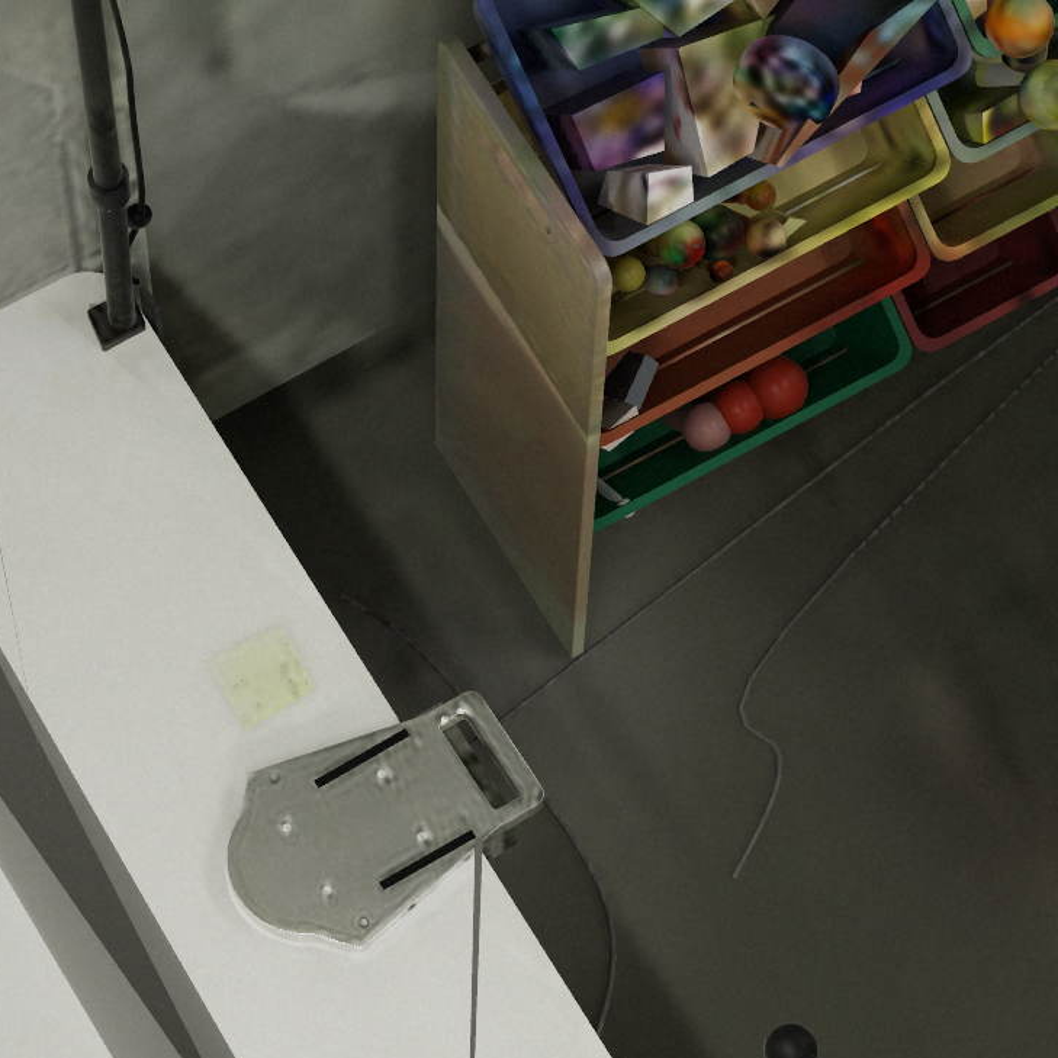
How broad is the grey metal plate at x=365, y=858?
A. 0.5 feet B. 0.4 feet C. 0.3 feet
A
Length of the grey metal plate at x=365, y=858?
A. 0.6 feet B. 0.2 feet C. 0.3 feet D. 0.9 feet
D
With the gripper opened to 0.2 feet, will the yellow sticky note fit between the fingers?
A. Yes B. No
B
